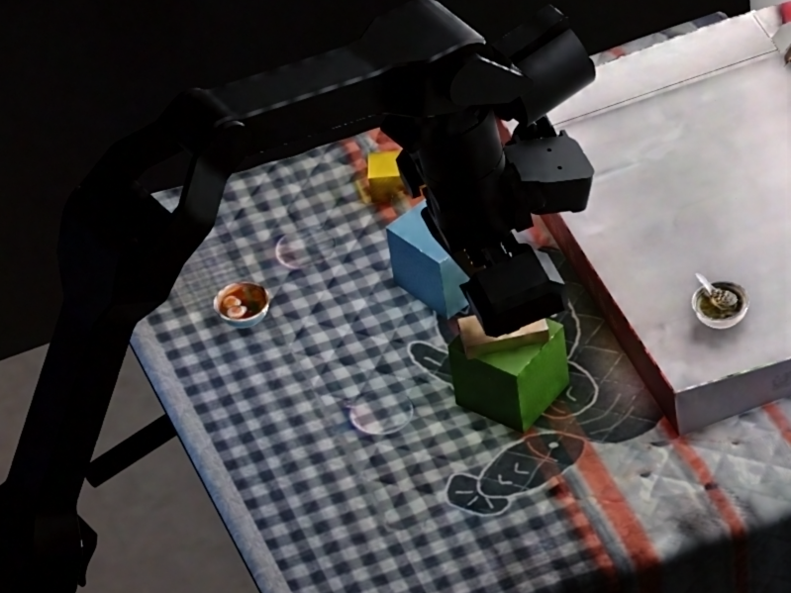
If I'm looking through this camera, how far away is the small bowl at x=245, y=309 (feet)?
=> Estimated at 9.8 ft.
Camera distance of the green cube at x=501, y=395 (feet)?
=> The green cube at x=501, y=395 sits about 9.4 ft away.
